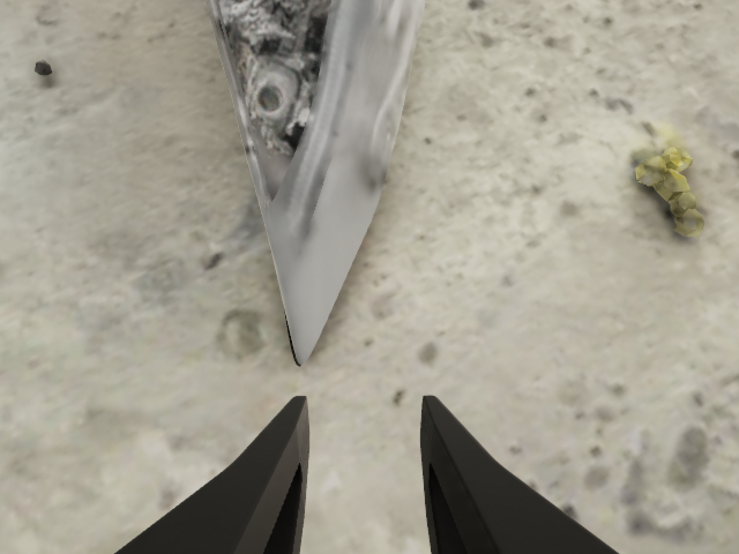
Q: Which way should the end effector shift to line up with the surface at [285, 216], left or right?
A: left
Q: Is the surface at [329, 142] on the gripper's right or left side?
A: left
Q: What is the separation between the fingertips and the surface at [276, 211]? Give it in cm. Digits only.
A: 11.5
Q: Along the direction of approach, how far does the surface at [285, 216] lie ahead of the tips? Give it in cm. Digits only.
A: 10.6
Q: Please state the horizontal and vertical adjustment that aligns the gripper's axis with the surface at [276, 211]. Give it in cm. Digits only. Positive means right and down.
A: [-3.7, -1.4]
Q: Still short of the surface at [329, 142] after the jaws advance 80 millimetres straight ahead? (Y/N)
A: Y
